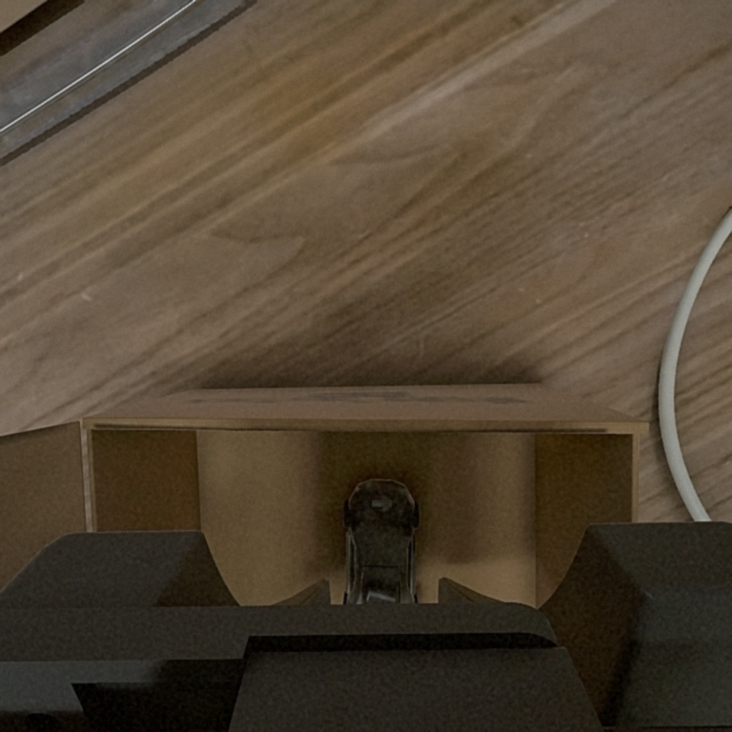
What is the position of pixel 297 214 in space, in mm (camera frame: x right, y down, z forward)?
(-28, -62, 161)

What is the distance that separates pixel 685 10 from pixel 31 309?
0.948 feet

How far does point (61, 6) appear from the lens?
158 millimetres

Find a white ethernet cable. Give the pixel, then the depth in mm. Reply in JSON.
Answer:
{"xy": [716, 238], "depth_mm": 157}

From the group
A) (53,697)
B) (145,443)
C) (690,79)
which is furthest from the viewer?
(690,79)

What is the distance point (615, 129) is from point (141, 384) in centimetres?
21.9

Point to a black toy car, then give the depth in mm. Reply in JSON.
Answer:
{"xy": [392, 521], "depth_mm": 151}

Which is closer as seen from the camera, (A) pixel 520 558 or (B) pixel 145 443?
(B) pixel 145 443

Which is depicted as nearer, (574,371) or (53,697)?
(53,697)

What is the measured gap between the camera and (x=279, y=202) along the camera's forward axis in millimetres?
161

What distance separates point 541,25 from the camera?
0.16m

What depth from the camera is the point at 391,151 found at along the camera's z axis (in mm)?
159

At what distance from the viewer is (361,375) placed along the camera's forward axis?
0.16m

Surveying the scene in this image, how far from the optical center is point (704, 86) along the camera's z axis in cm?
15.6

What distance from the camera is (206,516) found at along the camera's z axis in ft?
0.54

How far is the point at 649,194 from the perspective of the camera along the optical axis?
0.16 metres

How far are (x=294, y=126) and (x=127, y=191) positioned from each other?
7.3 cm

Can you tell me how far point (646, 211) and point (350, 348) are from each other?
0.13 meters

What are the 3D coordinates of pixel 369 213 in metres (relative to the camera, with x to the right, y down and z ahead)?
(0.001, -0.062, 0.160)
